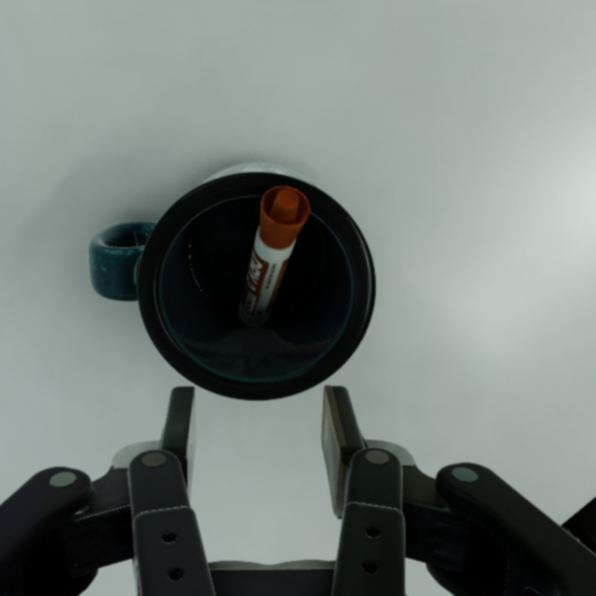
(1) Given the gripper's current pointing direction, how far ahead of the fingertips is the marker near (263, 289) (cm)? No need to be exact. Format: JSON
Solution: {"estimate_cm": 11}
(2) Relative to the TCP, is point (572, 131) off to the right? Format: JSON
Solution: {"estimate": true}
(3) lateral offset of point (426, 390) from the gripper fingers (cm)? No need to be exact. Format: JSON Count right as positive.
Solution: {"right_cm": 11}
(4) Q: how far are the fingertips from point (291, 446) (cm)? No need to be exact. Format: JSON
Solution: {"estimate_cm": 21}
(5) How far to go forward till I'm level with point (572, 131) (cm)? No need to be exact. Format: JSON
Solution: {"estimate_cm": 17}
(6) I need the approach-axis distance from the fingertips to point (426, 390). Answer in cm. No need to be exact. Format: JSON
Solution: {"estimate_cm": 17}
